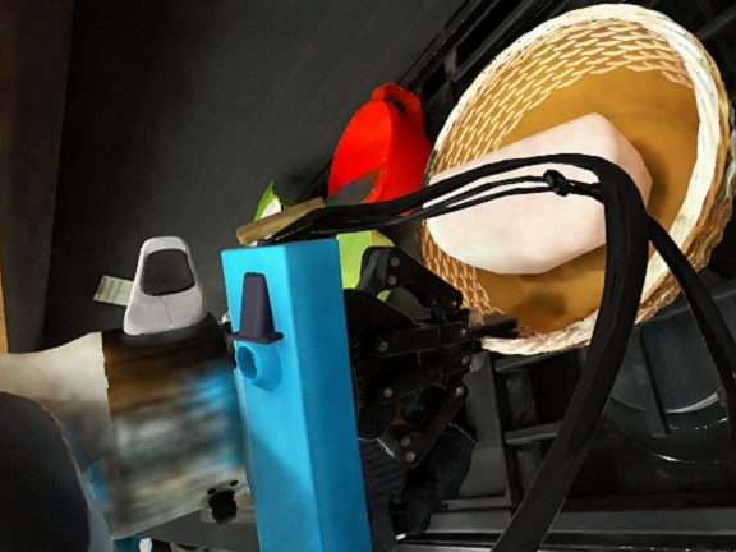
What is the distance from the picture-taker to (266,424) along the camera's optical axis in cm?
16.3

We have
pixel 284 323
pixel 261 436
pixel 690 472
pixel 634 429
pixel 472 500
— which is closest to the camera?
pixel 284 323

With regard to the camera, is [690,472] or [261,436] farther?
[690,472]

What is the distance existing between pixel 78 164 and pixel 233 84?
1.141 ft

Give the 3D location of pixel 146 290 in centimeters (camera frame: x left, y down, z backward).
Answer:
(10.2, 0.7, -22.4)

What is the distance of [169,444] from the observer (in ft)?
0.602

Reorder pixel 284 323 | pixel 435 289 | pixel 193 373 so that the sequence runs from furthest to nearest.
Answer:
1. pixel 435 289
2. pixel 193 373
3. pixel 284 323

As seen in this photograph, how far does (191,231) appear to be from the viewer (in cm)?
103.8

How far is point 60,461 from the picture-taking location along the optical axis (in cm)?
13.8

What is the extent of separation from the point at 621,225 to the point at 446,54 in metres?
0.566

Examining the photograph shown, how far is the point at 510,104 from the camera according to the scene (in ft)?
1.246

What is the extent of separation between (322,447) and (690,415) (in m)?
0.296

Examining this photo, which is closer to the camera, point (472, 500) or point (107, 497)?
point (107, 497)

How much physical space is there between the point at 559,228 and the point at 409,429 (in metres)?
0.145

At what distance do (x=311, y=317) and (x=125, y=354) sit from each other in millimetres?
92

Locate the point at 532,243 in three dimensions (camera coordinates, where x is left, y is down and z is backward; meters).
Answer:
(-0.100, -0.020, -0.301)

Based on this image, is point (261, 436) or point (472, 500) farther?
point (472, 500)

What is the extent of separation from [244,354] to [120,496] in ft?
0.250

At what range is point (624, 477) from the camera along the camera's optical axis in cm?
38.0

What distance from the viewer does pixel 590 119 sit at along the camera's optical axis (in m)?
0.287

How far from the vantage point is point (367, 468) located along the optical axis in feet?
1.443

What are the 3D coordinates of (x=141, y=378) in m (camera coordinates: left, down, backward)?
(0.087, 0.039, -0.187)

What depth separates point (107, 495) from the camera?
0.573 ft
